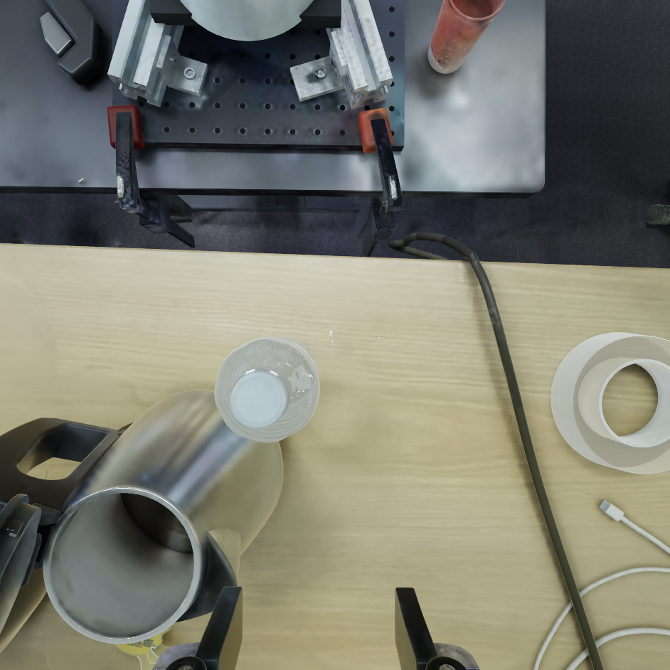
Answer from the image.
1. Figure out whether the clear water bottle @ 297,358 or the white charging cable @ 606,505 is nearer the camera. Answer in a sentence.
It's the clear water bottle.
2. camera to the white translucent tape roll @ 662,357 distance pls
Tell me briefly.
Roughly 389 millimeters.
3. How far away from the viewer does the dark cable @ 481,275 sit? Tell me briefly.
391 millimeters or so.
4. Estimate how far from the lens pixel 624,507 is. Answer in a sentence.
It's about 417 millimeters away.
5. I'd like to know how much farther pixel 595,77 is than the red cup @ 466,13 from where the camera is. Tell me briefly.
Approximately 800 millimeters.
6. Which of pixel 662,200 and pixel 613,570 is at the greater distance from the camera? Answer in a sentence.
I think pixel 662,200.
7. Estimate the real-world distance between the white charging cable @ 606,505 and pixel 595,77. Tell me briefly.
Straight line: 1290 millimeters.
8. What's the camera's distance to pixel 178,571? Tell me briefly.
Approximately 324 millimeters.
